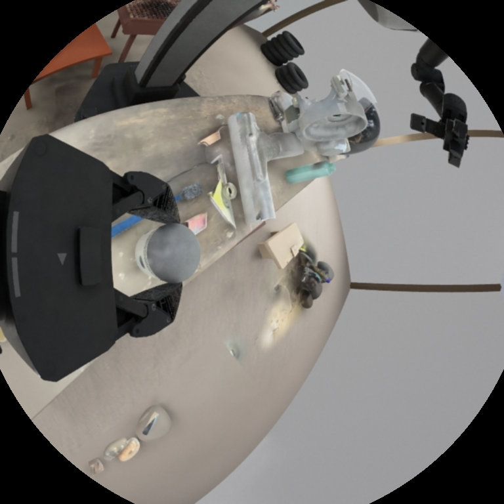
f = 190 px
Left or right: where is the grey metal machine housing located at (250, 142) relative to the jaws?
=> Right
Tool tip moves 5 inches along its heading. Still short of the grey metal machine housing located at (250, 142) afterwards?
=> No
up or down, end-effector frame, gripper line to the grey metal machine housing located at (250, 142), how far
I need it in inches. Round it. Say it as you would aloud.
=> Up: seven inches
